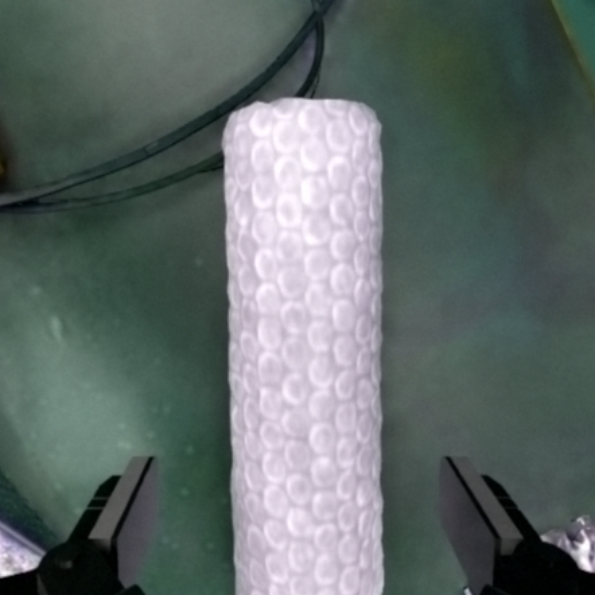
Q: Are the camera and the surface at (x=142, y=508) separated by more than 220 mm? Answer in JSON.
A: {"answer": false}
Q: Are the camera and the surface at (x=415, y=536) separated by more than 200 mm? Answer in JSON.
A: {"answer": true}
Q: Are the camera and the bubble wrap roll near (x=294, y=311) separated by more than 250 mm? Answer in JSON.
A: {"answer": false}
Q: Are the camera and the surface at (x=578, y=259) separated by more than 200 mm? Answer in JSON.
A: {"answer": true}
